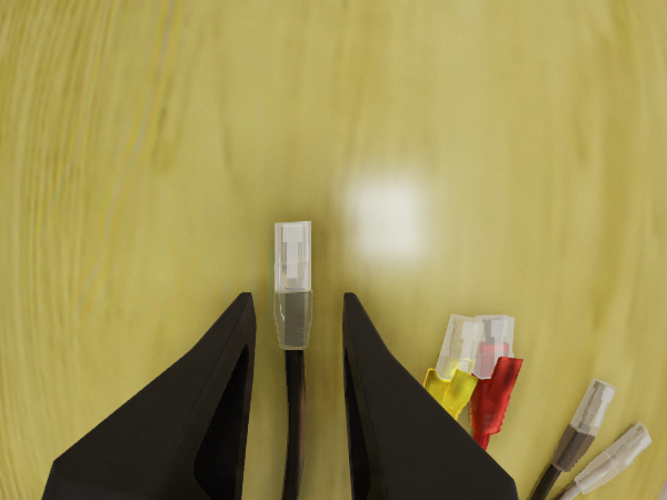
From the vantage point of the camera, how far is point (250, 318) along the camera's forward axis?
0.114m

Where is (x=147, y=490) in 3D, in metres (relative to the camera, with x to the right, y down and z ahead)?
(-0.026, 0.033, 0.046)

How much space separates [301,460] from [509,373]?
8.1cm

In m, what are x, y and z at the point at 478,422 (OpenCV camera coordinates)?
(0.053, 0.062, 0.133)

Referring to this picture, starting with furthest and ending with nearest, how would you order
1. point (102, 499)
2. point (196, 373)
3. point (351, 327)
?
point (351, 327) → point (196, 373) → point (102, 499)

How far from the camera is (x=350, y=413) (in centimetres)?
10.2

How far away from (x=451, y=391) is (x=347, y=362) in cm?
4.3

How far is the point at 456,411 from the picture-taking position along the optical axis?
0.132m

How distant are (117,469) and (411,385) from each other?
5.3 centimetres

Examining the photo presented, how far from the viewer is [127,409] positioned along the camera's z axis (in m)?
0.062

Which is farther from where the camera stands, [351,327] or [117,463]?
[351,327]

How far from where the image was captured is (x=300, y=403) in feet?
0.436

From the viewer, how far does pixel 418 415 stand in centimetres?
6.4

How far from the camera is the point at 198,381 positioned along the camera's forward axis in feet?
0.237

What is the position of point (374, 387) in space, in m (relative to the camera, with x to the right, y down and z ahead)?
(0.008, 0.025, 0.072)

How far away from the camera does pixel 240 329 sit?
0.100 m

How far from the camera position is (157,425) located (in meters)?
0.059

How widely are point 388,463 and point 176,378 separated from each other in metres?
0.044

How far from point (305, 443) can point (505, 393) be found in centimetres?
7.4

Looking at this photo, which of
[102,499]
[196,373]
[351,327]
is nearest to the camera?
[102,499]

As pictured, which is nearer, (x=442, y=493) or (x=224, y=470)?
(x=442, y=493)

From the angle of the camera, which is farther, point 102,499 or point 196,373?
point 196,373
